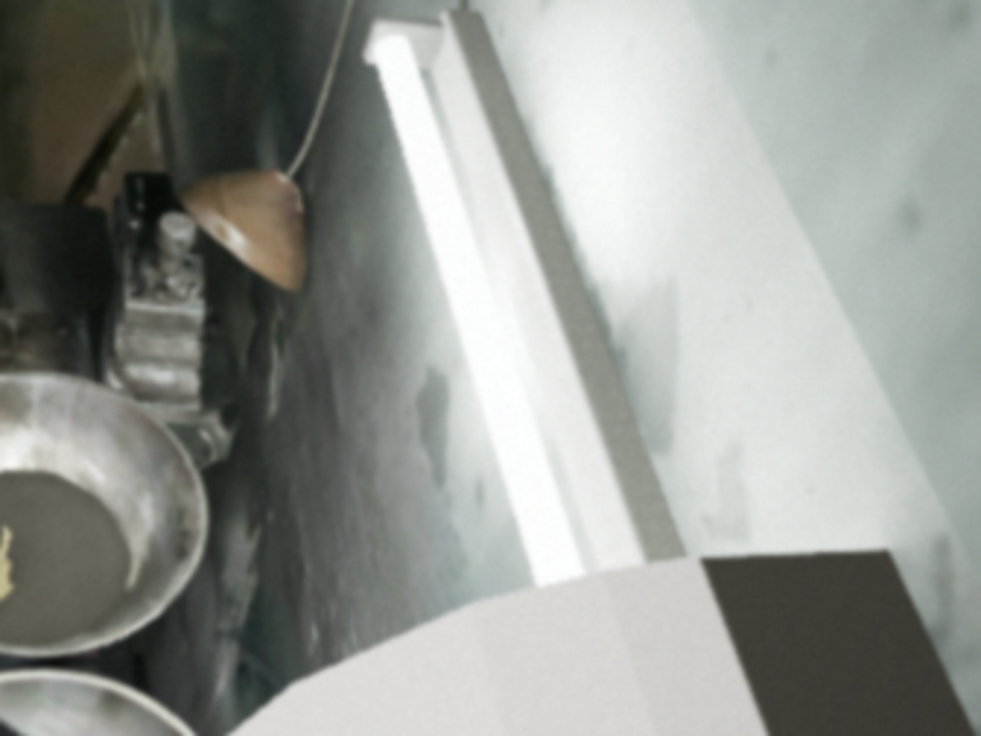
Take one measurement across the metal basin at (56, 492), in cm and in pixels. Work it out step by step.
Physical size ≈ 27.4 cm
Edges: (27, 370), (27, 656)
Size in pixels = 656 - 370 = 286 px
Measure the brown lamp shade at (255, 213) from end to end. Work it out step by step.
Physical size ≈ 11.9 cm
Edges: (218, 175), (306, 264)
Size in pixels = √((306 - 218)² + (264 - 175)²) = 125 px
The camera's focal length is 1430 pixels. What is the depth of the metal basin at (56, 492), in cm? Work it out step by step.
Distance = focal length × physical size / size in pixels = 1430 × 27.4 / 286 = 137.0 cm
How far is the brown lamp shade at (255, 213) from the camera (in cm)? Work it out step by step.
Distance = focal length × physical size / size in pixels = 1430 × 11.9 / 125 = 136.1 cm
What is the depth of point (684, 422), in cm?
76.6
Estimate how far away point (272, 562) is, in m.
1.574
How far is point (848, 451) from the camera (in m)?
0.637
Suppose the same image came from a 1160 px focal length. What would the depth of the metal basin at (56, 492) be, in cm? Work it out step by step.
Distance = focal length × physical size / size in pixels = 1160 × 27.4 / 286 = 111.1 cm
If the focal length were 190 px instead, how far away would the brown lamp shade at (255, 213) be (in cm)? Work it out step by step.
Distance = focal length × physical size / size in pixels = 190 × 11.9 / 125 = 18.1 cm
